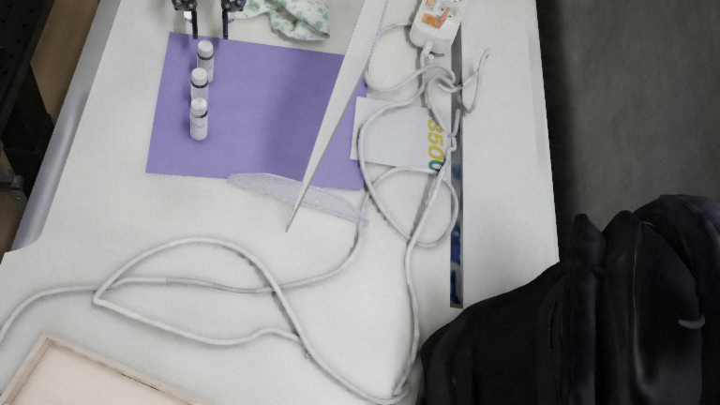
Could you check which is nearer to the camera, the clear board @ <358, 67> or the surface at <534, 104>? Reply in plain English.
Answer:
Of the clear board @ <358, 67> and the surface at <534, 104>, the one in front from the camera's view is the clear board @ <358, 67>.
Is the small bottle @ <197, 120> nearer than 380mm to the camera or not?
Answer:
No.
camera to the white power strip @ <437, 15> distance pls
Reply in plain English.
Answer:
Relative to the camera, the white power strip @ <437, 15> sits at a depth of 1119mm.
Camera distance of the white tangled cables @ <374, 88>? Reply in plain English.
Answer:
Looking through the camera, the white tangled cables @ <374, 88> is about 1049mm away.
